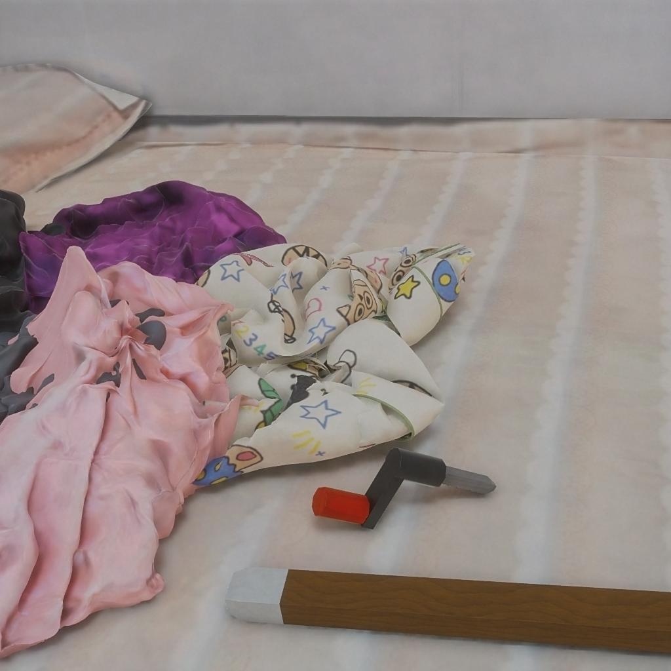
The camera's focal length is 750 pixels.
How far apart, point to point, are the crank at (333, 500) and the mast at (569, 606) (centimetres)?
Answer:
13.2 centimeters
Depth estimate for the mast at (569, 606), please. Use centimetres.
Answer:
35.3 centimeters
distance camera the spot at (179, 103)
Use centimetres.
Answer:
109.1 centimeters
